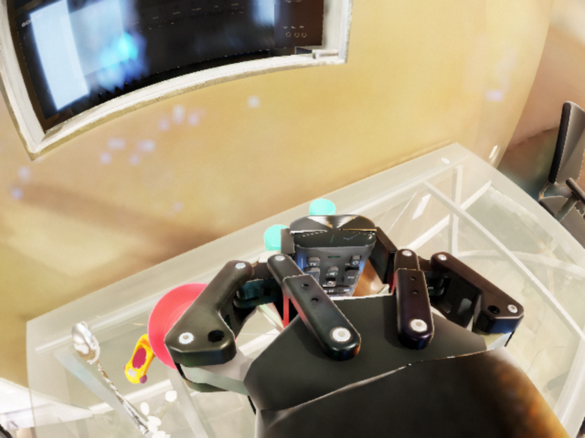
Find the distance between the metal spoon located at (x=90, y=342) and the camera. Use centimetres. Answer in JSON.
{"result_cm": 27.9}
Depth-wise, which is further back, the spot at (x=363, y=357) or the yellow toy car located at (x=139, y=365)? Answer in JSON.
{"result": "yellow toy car located at (x=139, y=365)"}
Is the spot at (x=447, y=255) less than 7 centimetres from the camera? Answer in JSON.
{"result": false}
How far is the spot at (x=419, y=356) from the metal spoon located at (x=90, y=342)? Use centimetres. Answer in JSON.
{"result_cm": 43.4}
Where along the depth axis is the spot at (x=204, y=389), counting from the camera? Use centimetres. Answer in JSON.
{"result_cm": 7.6}
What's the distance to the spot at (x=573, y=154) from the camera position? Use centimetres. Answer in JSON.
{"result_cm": 85.0}
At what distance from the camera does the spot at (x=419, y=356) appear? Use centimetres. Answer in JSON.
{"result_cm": 6.5}
